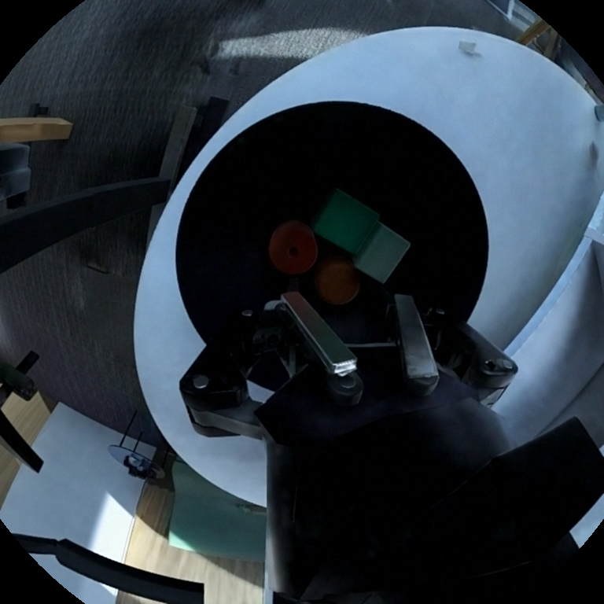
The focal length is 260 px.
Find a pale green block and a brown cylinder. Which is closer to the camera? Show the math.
Pale green block: at (381, 262), depth: about 14.6 cm
Brown cylinder: at (335, 285), depth: about 16.8 cm
Comparison: 14.6 < 16.8
Answer: pale green block
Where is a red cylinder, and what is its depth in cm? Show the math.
Location: (301, 249)
Opposite edges: (268, 247), (317, 247)
Size in the image = 317 - 268 = 49 px
Actual size: about 2.9 cm
Distance from the camera = focal length * actual size / size in the image = 260 * 2.9 / 49 = 15.4 cm
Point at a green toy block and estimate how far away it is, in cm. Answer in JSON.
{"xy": [336, 219], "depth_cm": 14.6}
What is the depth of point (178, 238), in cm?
10.8
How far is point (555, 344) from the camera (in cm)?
14.4
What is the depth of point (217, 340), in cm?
9.8
